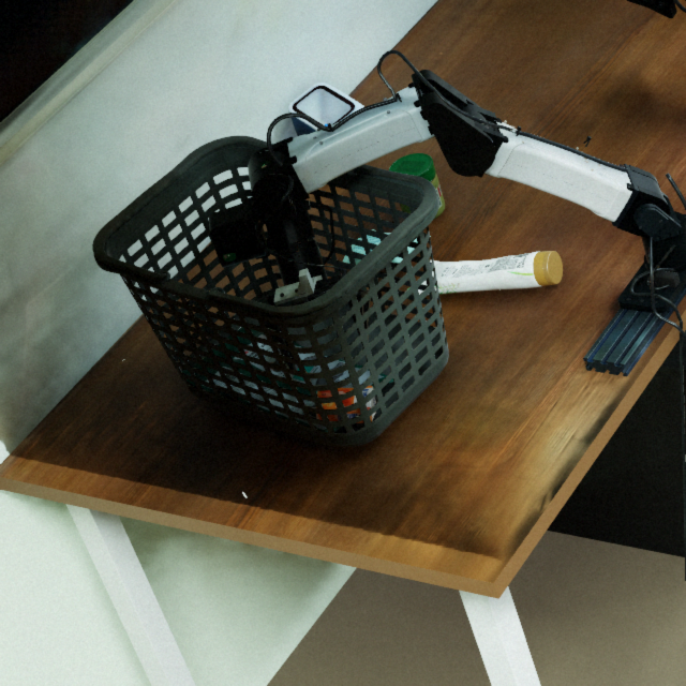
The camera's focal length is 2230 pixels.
(1) Work out how far the grey plastic basket at <418, 367> is from the camera's viewpoint. Use metres. Reply in plain English.
Solution: About 2.90 m from the camera.
(2) Need depth of pixel <662, 353> from the camera. Use metres. Reply in plain English.
Solution: Somewhere near 2.91 m.
(3) What depth would a depth sensor at the camera report for pixel <50, 464>, in metres? Reply in plain English.
Solution: Roughly 3.07 m.
(4) Is pixel <293, 597> farther from the camera than pixel <124, 164>, or is it the other way around? Reply in plain English.
Solution: Pixel <293, 597> is more distant.
